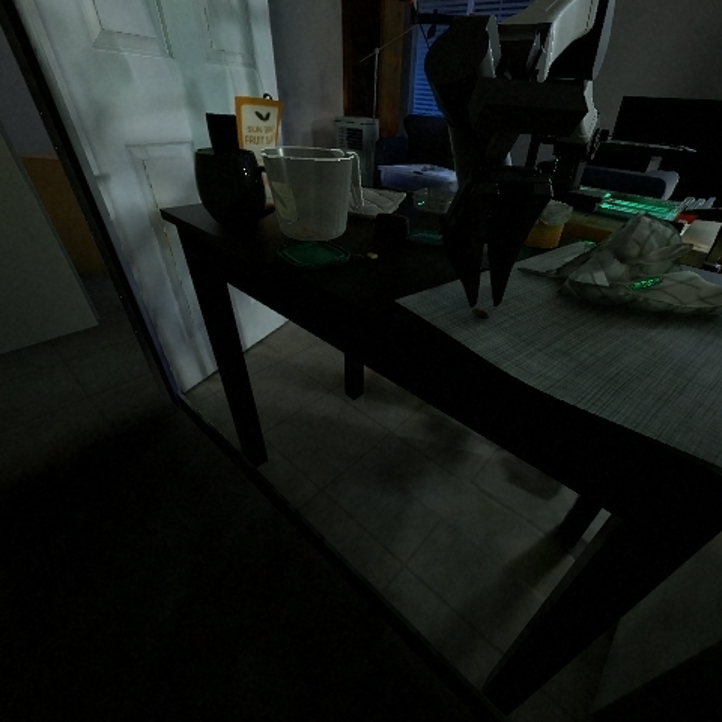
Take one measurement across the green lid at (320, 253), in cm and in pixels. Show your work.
Actual size: about 9.1 cm
Endpoints: (284, 260), (345, 250)
Size in the image = sqrt((345 - 284)^2 + (260 - 250)^2) = 62 px
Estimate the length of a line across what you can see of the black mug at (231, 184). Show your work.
Actual size: about 10.3 cm
Endpoints: (198, 193), (263, 176)
Size in the image = sqrt((263 - 198)^2 + (193 - 176)^2) = 67 px
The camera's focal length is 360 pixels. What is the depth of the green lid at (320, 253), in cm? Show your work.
Distance from the camera = focal length * actual size / size in the image = 360 * 9.1 / 62 = 52.8 cm
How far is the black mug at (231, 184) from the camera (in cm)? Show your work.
Distance from the camera = focal length * actual size / size in the image = 360 * 10.3 / 67 = 55.3 cm
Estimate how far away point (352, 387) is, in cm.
132.5
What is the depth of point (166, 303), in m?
1.177
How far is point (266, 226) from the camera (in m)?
0.623
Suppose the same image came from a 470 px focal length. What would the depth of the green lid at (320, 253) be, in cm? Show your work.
Distance from the camera = focal length * actual size / size in the image = 470 * 9.1 / 62 = 69.0 cm
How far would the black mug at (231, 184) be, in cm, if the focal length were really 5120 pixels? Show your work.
Distance from the camera = focal length * actual size / size in the image = 5120 * 10.3 / 67 = 787.1 cm
